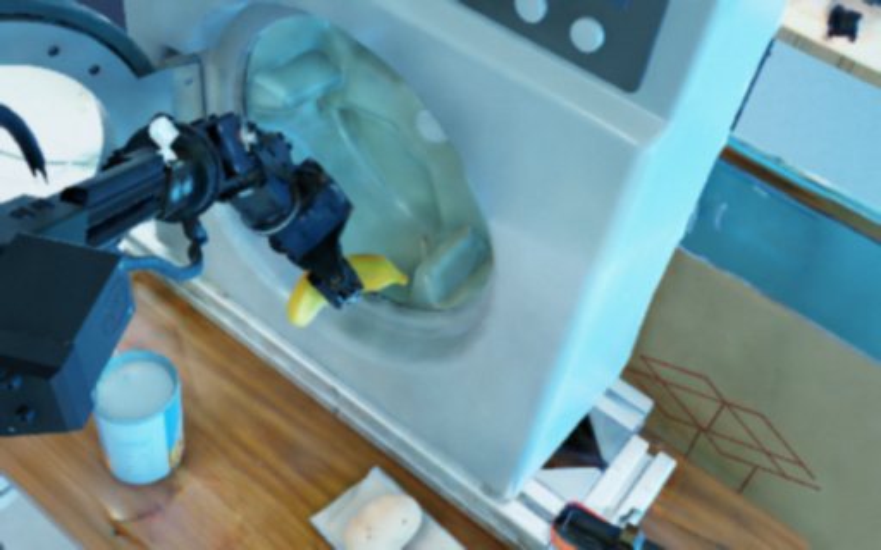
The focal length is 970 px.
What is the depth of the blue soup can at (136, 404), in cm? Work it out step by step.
Physical size ≈ 10.1 cm
Opposite edges: (131, 350), (144, 482)
Apparent size = √((144 − 131)² + (482 − 350)²) = 133 px
Distance from the camera = focal length × physical size / apparent size = 970 × 10.1 / 133 = 73.7 cm
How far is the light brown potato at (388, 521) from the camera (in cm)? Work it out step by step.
Physical size ≈ 5.1 cm
Opposite edges: (351, 521), (421, 521)
Apparent size = 421 − 351 = 70 px
Distance from the camera = focal length × physical size / apparent size = 970 × 5.1 / 70 = 70.7 cm
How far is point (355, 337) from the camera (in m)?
0.729
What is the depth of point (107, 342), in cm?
30.0
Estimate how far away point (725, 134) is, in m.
0.579
